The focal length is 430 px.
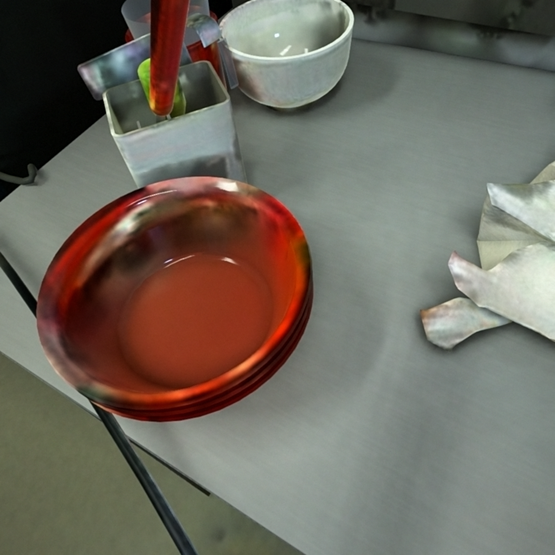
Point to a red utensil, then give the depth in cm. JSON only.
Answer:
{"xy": [163, 59], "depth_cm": 23.9}

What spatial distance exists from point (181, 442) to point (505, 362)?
0.210 m

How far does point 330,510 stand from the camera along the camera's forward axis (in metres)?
0.238

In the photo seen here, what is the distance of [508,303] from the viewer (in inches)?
10.45

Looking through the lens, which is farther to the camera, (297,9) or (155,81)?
(297,9)

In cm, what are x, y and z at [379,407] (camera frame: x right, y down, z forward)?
(6.3, 8.0, 26.7)

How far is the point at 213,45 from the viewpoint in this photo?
414mm

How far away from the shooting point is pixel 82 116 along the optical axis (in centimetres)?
53.6

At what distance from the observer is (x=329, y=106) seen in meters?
0.446

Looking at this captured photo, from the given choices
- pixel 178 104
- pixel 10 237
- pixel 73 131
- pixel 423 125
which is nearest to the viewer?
pixel 178 104

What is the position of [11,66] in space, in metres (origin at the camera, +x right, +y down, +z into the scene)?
(-0.272, -0.215, 0.444)

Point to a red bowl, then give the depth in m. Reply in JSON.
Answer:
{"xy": [178, 248], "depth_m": 0.316}

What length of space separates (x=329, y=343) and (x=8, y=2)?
44.7 cm

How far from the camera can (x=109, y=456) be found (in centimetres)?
117.9

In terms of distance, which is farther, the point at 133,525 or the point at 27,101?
the point at 133,525

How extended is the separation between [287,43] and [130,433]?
16.42 inches

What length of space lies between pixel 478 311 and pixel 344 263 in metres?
0.100

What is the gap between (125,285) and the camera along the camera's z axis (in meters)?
0.301

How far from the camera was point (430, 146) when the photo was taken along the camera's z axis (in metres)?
0.397
